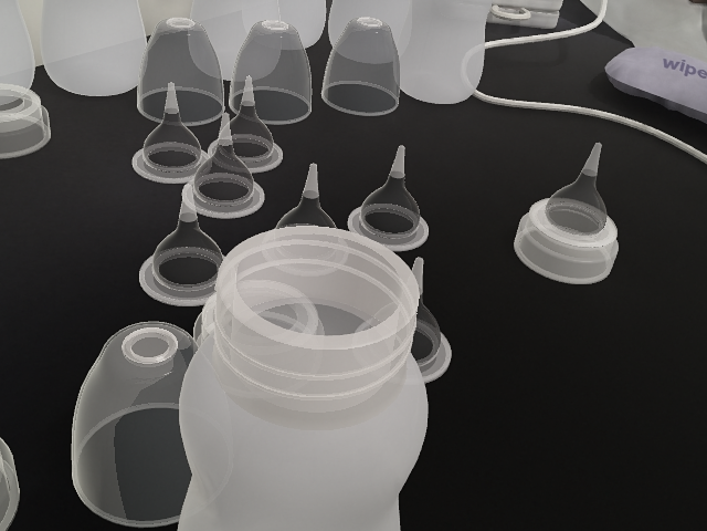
**Question:** Is the camera more than 60 centimetres away from the baby bottle teat at (180, 146)?
**Answer:** no

**Question:** Who's closer to the camera, the clear dome cap at (361, 71) or the white baby bottle at (304, 434)?
**Answer:** the white baby bottle

**Question:** Along the viewing direction, how far away is the point at (692, 323)? I need it in centimeters. Round it. Write numbers in words.
**Answer:** thirty-two centimetres

